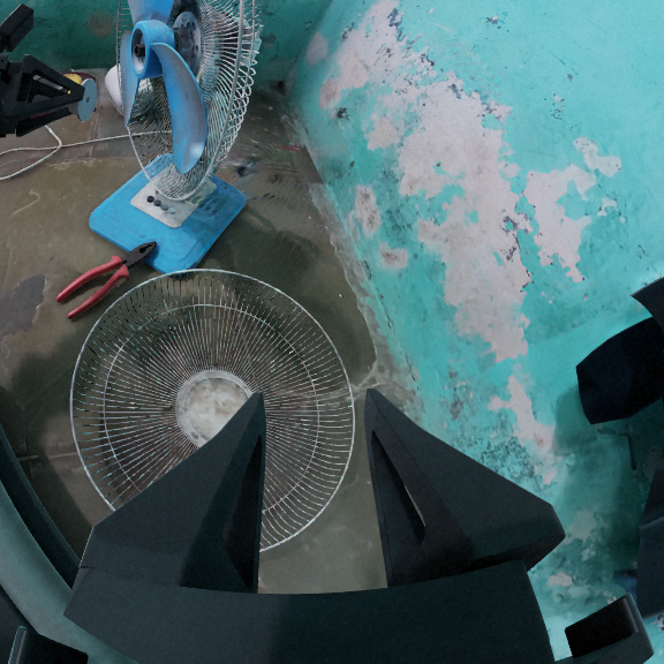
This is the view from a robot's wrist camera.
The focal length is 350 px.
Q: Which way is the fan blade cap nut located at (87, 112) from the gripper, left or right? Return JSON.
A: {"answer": "left"}
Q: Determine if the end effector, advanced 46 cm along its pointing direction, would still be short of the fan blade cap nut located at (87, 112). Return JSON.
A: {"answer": false}
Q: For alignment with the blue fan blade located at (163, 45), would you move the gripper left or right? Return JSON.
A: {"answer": "left"}
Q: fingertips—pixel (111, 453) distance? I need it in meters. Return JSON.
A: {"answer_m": 0.419}
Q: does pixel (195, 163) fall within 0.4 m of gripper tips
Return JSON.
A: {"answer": true}
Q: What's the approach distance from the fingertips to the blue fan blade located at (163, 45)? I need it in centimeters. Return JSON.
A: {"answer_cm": 26.6}
